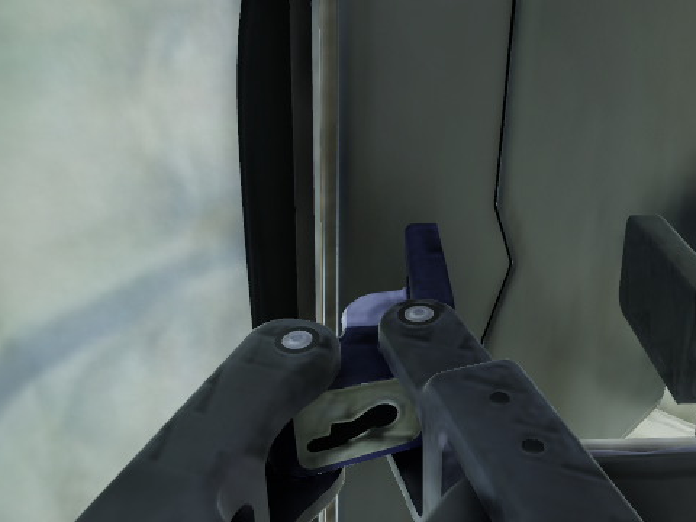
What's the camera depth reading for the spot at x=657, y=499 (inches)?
3
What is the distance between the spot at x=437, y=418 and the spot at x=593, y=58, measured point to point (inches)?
6
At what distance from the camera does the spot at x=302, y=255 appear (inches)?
7
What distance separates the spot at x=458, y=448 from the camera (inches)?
3
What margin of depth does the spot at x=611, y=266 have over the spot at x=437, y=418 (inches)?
7
